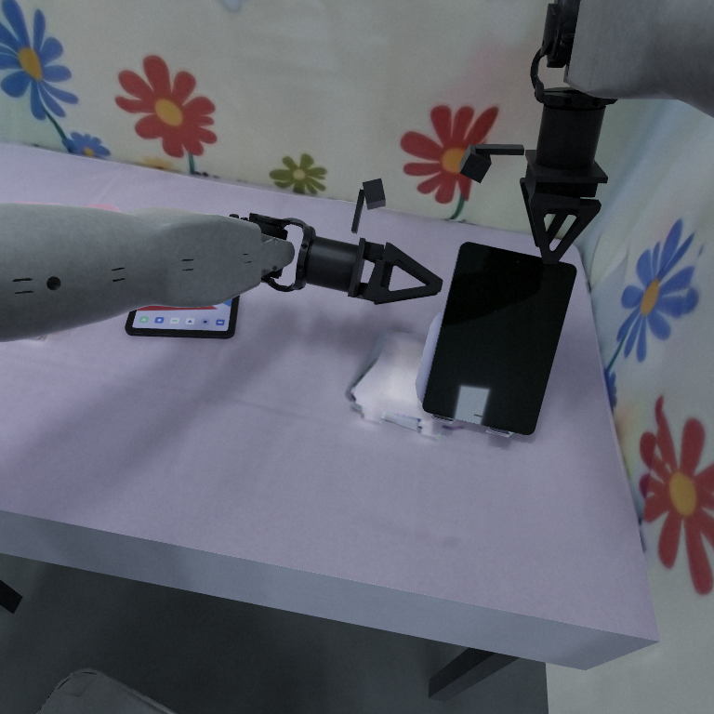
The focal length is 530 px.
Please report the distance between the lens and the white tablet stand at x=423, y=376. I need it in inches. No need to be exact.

25in

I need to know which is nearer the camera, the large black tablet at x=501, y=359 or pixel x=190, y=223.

pixel x=190, y=223

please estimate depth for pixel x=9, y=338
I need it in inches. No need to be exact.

16in

